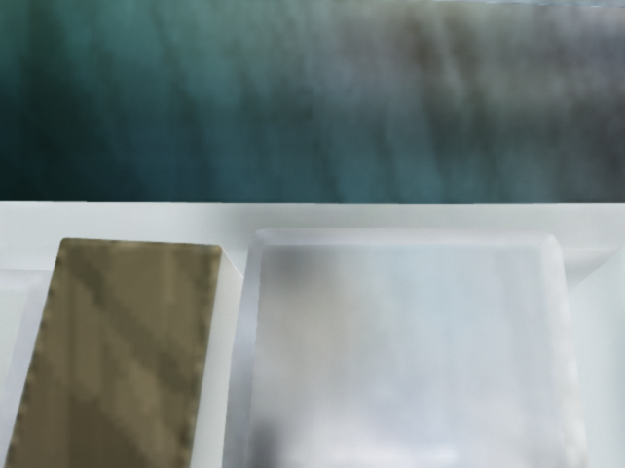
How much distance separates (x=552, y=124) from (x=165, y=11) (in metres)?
0.233

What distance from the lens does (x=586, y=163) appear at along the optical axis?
270 mm

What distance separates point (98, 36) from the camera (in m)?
0.332

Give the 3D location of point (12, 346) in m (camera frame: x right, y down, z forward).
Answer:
(-0.079, 0.030, 0.147)

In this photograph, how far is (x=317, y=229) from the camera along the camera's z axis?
13.2 centimetres

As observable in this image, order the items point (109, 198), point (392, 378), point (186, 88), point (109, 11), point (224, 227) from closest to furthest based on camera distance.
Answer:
point (392, 378) → point (224, 227) → point (109, 198) → point (186, 88) → point (109, 11)

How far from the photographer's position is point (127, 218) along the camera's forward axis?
158 mm

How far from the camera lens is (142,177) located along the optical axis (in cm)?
29.2

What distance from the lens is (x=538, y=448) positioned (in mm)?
103

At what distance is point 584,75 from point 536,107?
36 millimetres

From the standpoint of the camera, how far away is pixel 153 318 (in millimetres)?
134

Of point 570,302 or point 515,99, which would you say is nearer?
point 570,302

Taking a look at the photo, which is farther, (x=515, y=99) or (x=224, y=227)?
(x=515, y=99)

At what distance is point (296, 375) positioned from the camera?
11.5 cm

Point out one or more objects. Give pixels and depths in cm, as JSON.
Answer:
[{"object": "packet", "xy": [385, 415], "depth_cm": 10.9}]

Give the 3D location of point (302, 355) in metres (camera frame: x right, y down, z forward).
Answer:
(-0.002, 0.027, 0.116)

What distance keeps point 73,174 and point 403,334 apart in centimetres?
23.7
